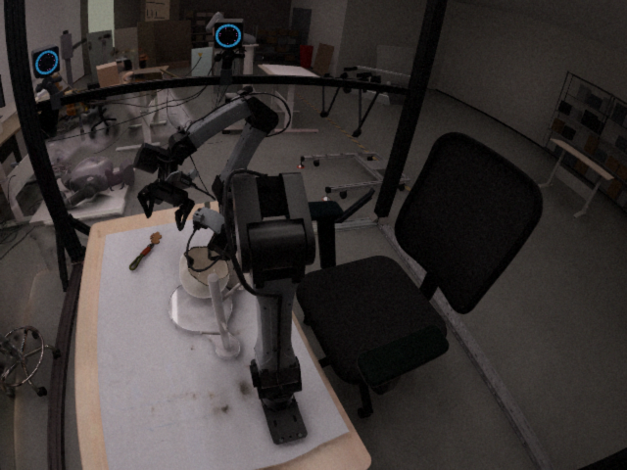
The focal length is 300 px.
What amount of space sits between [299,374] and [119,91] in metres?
1.362

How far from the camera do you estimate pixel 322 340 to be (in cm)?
93.8

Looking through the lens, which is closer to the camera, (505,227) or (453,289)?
(505,227)

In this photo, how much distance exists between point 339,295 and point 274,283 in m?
0.723

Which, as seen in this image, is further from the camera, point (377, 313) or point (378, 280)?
point (378, 280)

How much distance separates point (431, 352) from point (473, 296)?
0.338 meters

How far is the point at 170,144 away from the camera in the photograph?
0.715m

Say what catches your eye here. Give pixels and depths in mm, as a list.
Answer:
- office chair [475, 190]: 903 mm
- white stand [179, 308]: 690 mm

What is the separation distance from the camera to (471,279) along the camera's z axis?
896 mm

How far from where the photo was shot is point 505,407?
1111 millimetres

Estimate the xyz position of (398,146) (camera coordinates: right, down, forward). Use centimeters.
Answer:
(53.0, -55.4, 178.3)

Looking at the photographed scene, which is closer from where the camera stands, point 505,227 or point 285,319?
point 285,319

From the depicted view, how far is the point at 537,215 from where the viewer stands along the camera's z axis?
2.195ft

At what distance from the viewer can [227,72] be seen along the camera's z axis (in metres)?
1.195

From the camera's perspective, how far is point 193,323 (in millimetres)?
666

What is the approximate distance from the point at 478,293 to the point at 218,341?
0.763 metres

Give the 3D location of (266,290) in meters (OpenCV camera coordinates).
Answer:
(-0.059, 0.070, 0.376)

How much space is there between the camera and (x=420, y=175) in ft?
3.431
